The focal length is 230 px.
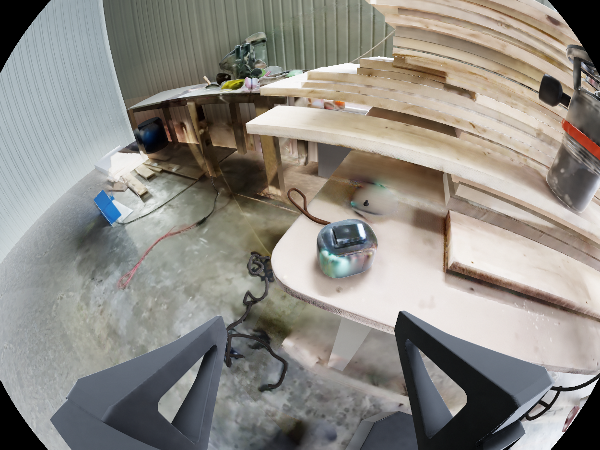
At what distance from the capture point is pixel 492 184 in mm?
234

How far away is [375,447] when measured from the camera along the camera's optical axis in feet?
1.438

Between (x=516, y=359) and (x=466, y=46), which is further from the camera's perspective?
(x=466, y=46)

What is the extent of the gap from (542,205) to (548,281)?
0.359 feet

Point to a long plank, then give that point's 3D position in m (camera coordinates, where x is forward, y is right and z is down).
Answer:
(396,142), at (0.282, 0.130, -0.112)

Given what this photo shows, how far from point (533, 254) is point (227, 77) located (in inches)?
78.84

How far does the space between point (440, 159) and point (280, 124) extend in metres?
0.237

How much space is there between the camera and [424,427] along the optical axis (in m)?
0.058

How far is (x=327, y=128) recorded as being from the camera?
0.314 m

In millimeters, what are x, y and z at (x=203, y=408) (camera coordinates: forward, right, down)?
(70, -41, 77)

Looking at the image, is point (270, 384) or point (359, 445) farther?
point (270, 384)

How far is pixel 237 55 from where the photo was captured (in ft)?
4.089

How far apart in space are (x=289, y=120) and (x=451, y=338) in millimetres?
360

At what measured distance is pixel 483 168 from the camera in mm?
240

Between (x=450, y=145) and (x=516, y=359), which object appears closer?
(x=516, y=359)

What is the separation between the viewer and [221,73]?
1499 millimetres

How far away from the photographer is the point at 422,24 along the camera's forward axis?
24.6 cm

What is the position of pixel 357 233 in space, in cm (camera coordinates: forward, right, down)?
(22.8, 5.8, 0.9)
